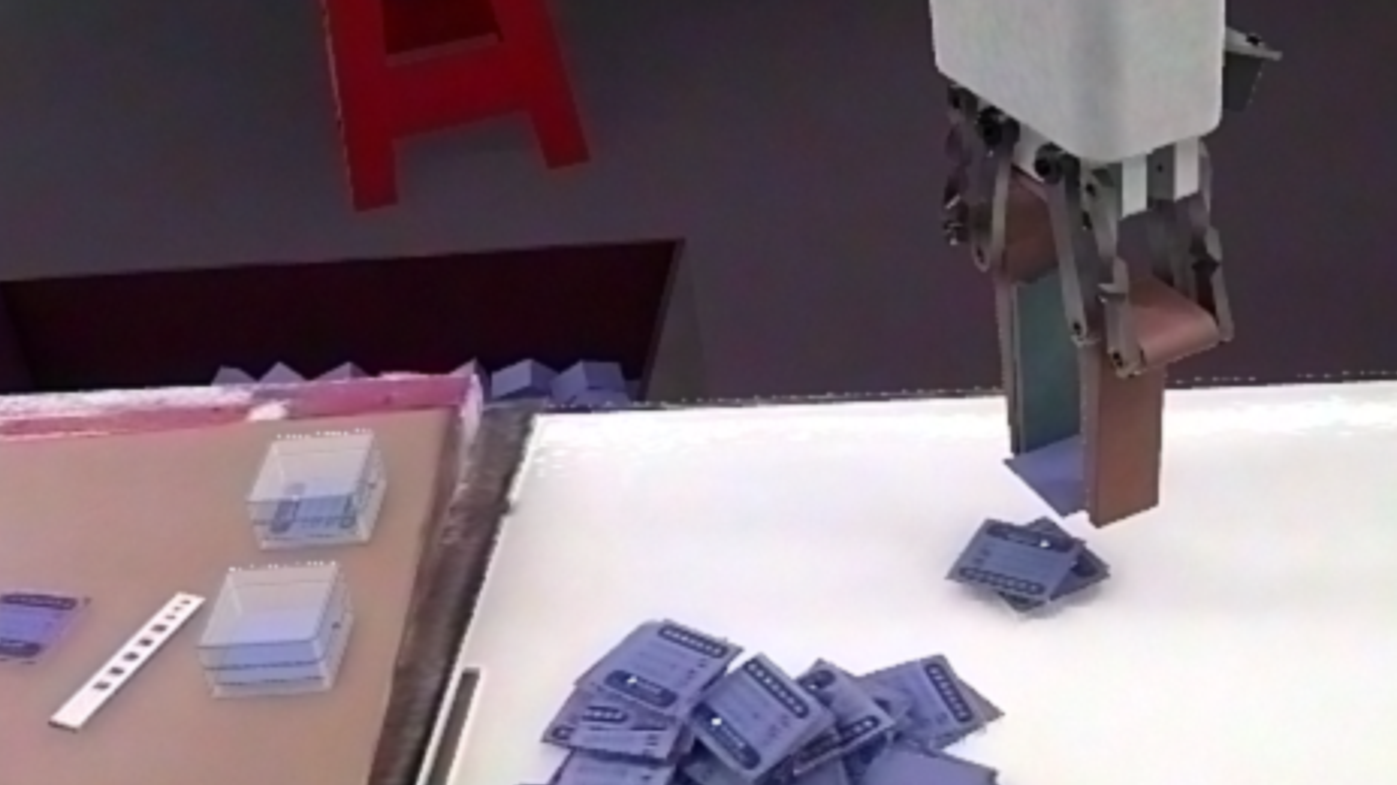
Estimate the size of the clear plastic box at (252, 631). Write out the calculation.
True size ≈ 4.6 cm
Opposite edges: (196, 635), (352, 624)
Apparent size = √((352 - 196)² + (635 - 624)²) = 156 px
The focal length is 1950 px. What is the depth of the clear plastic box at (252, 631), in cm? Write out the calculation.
Distance from the camera = focal length · true size / apparent size = 1950 · 4.6 / 156 = 57.5 cm
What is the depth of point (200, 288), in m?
1.423
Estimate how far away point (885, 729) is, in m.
0.532
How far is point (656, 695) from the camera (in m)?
0.540
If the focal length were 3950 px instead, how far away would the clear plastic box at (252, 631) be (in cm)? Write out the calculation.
Distance from the camera = focal length · true size / apparent size = 3950 · 4.6 / 156 = 116.5 cm
